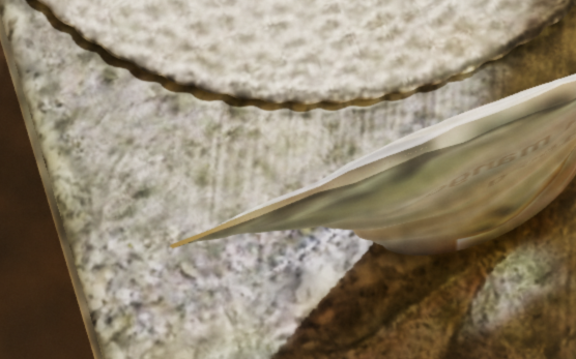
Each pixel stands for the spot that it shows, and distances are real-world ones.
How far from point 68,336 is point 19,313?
0.036m

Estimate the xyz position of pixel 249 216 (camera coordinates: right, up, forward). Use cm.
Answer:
(-1.3, -1.2, 52.7)

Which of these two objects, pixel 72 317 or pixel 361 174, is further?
pixel 72 317

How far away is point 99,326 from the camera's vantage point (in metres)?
0.753

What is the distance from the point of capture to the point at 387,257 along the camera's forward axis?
0.751 meters

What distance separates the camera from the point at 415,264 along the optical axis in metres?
0.749

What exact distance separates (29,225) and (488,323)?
0.419m

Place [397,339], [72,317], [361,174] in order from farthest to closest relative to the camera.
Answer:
[72,317]
[397,339]
[361,174]

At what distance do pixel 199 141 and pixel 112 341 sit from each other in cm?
10.3

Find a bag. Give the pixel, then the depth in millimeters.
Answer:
(540, 141), 602 millimeters

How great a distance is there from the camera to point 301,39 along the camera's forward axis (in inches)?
30.58

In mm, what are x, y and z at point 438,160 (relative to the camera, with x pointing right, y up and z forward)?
(51, 6, 556)

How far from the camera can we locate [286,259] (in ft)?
2.472

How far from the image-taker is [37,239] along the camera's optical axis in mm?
1064

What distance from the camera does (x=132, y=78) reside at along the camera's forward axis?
782 millimetres

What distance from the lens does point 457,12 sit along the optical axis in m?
0.776

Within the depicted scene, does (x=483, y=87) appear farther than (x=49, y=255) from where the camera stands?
No

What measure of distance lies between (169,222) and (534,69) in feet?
0.613
